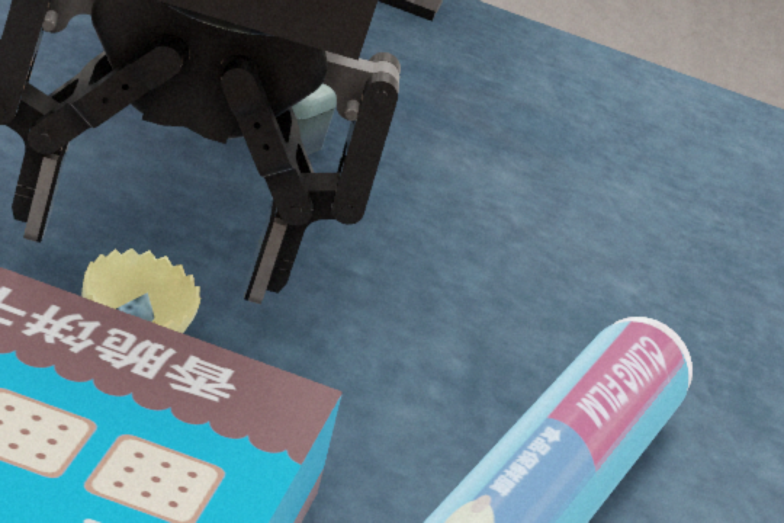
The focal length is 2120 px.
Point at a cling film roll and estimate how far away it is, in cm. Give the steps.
Location: (527, 478)
Opposite edges: (529, 408), (614, 487)
Size in pixels = sqrt((614 - 529)^2 + (487 - 408)^2) = 116 px
True size ≈ 4.3 cm
Depth = focal length * true size / size in pixels = 2120 * 4.3 / 116 = 78.6 cm
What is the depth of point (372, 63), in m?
0.754
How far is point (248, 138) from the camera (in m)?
0.747
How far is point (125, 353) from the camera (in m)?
0.713
